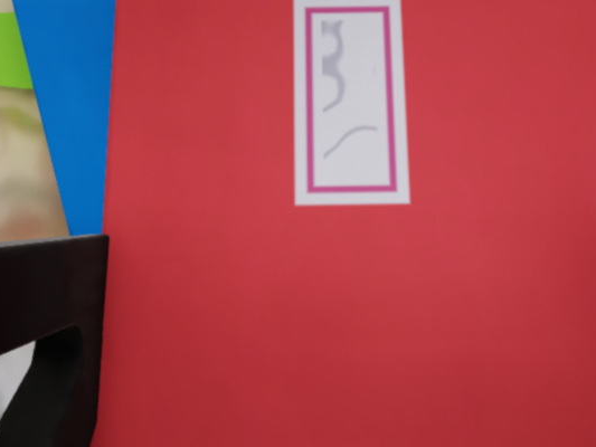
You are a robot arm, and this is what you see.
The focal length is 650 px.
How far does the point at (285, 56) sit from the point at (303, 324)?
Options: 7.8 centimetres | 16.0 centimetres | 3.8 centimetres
3.8 centimetres
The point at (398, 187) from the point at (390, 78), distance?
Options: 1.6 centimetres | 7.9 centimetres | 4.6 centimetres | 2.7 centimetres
1.6 centimetres
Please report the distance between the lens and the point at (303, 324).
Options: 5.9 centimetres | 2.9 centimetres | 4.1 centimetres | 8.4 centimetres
8.4 centimetres
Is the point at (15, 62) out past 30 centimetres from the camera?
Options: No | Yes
No
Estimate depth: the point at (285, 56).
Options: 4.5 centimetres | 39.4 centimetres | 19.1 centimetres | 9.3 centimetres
9.3 centimetres
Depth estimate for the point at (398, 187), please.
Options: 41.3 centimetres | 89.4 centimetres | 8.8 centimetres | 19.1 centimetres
8.8 centimetres
